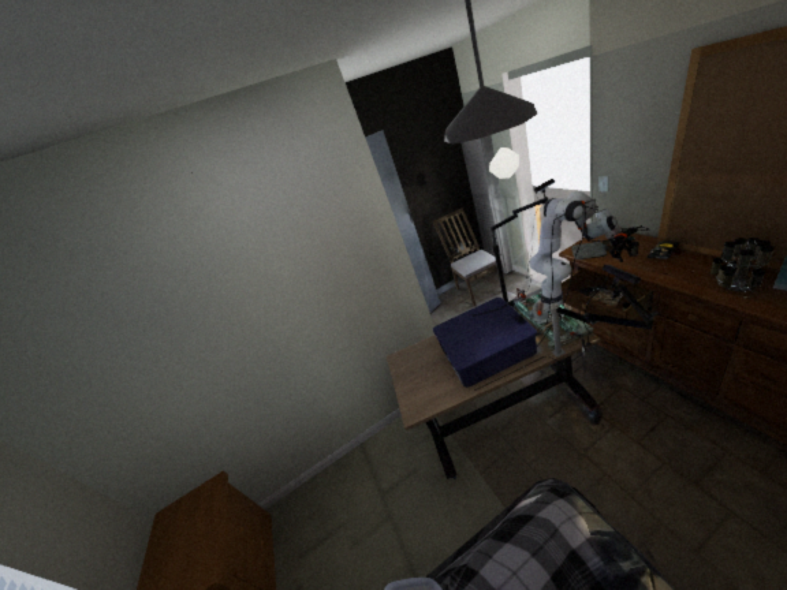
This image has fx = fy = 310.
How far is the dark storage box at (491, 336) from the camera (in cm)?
180.3
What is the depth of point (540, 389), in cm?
229.3
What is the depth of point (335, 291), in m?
1.970
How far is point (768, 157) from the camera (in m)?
1.486
